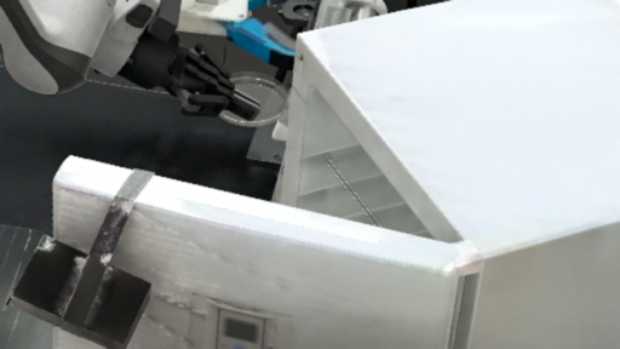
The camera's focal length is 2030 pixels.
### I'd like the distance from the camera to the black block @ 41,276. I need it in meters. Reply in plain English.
Depth: 1.63 meters.

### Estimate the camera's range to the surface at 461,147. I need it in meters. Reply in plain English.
The depth is 1.72 meters.

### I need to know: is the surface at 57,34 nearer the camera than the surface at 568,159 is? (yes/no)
no

